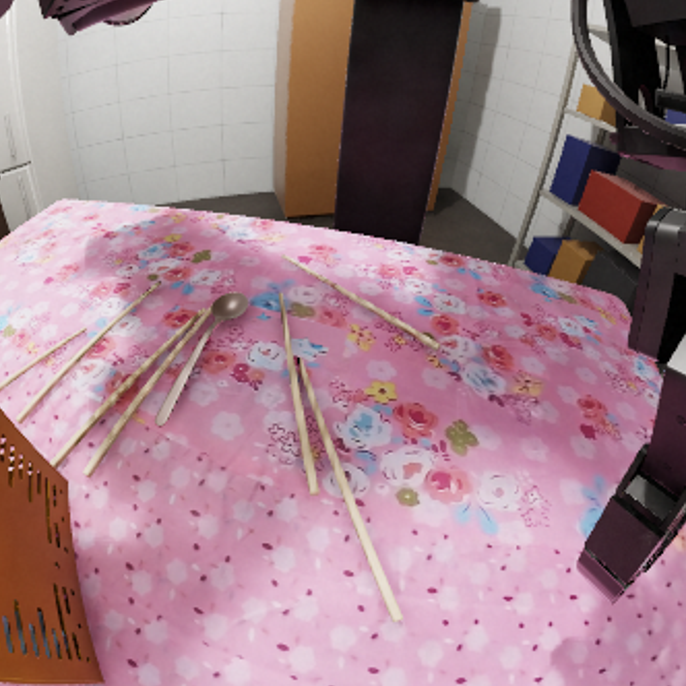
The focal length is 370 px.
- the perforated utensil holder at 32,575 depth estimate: 11.8 centimetres
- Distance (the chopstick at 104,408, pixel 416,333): 29.1 centimetres
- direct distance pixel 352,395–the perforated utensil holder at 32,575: 26.5 centimetres
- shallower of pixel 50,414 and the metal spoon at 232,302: pixel 50,414
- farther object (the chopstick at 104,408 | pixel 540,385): pixel 540,385
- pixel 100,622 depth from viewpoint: 14.8 centimetres
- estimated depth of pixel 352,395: 30.2 centimetres
